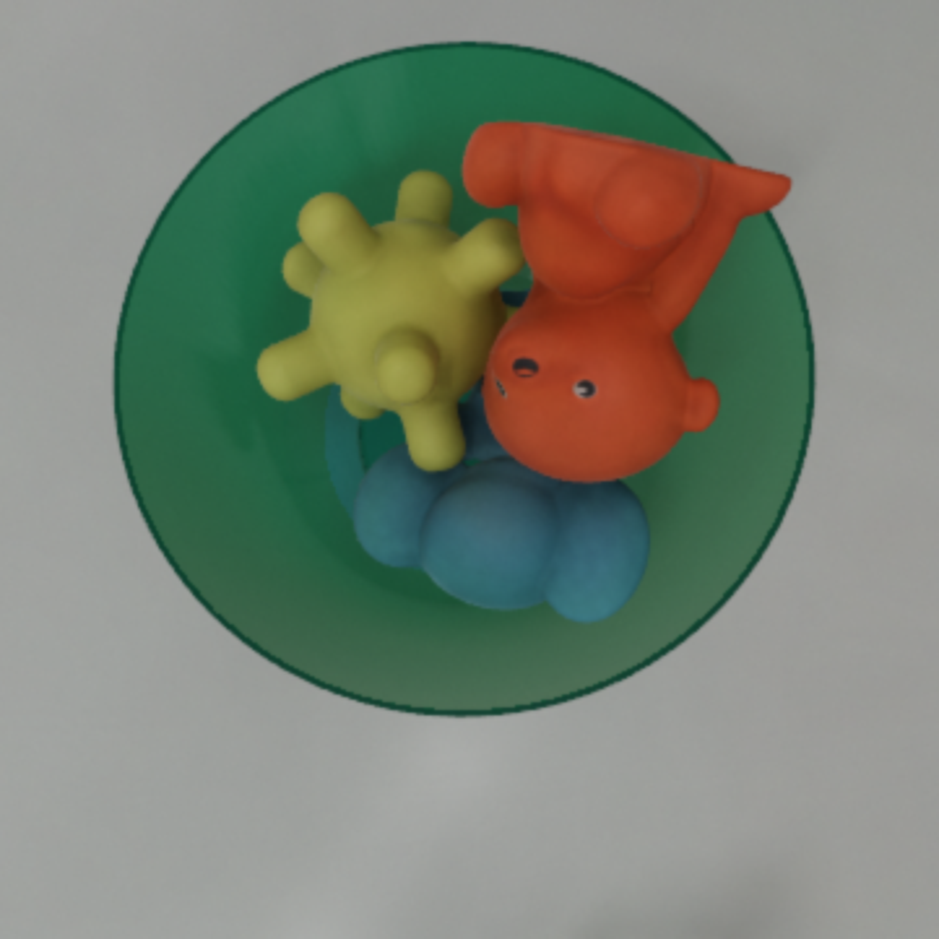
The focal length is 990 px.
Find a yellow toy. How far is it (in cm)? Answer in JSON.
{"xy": [420, 323], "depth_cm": 23.0}
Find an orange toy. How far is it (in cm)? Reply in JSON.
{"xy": [643, 238], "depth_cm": 19.0}
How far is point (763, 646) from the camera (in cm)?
27.8
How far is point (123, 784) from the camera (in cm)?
28.1
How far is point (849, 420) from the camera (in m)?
0.29
